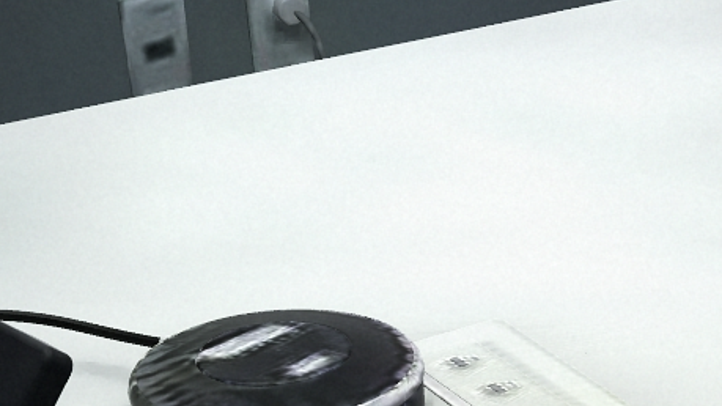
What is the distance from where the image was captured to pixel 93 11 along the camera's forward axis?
113.39 inches

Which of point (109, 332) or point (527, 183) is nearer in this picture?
point (109, 332)

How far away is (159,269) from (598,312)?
0.806 feet

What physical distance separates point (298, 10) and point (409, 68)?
3.673 feet

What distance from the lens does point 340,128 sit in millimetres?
1743

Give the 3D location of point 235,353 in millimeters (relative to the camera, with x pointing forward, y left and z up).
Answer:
(1345, 58, -69)

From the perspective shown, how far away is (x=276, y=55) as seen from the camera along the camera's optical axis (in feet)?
9.768

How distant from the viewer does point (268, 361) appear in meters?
1.333

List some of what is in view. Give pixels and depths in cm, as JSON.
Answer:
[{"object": "black disc", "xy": [315, 391], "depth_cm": 130.5}]

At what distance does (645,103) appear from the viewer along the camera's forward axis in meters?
1.748

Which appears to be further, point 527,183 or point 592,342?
point 527,183

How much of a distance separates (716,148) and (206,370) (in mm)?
446

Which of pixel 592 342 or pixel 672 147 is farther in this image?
pixel 672 147

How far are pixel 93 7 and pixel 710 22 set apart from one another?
3.632 ft

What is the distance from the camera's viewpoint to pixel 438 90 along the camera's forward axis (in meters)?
1.797

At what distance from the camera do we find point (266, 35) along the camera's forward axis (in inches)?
116.77

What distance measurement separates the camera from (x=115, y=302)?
150.9 centimetres

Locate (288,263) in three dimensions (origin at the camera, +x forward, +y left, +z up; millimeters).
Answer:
(1544, 38, -32)
